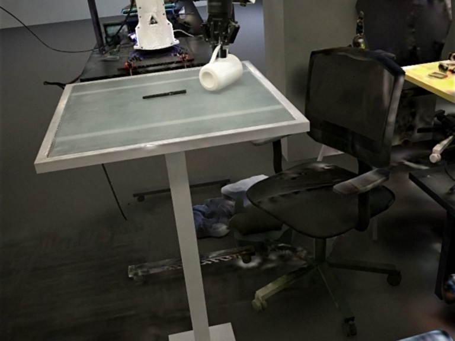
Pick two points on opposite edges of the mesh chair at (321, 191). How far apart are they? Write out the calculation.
Actual size: about 60.7 cm
Edge pixels: (247, 190), (393, 192)
Size in the image = sqrt((393 - 247)^2 + (192 - 190)^2) = 146 px
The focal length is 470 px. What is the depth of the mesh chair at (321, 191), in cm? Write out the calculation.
Depth = focal length * actual size / size in the image = 470 * 60.7 / 146 = 195.4 cm
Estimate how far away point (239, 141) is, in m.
1.152
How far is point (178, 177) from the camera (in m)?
1.500
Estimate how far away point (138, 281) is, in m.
2.337
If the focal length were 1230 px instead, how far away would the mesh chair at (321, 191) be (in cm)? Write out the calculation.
Depth = focal length * actual size / size in the image = 1230 * 60.7 / 146 = 511.4 cm
